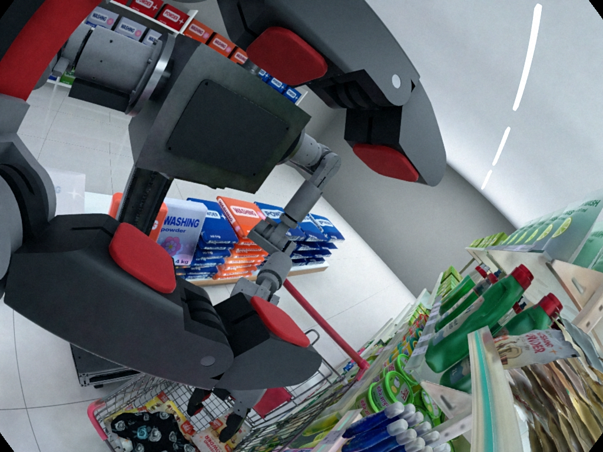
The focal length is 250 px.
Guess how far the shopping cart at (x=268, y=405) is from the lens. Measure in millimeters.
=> Approx. 719mm
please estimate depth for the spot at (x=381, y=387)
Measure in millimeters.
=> Approx. 537mm
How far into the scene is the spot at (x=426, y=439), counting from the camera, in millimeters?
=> Approx. 316mm
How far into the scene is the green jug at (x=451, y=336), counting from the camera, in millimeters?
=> Approx. 475mm
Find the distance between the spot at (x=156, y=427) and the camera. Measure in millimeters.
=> Approx. 470mm
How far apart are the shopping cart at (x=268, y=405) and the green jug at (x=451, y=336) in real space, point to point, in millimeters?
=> Approx. 639mm
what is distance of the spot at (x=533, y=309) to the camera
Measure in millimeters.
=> Approx. 348mm
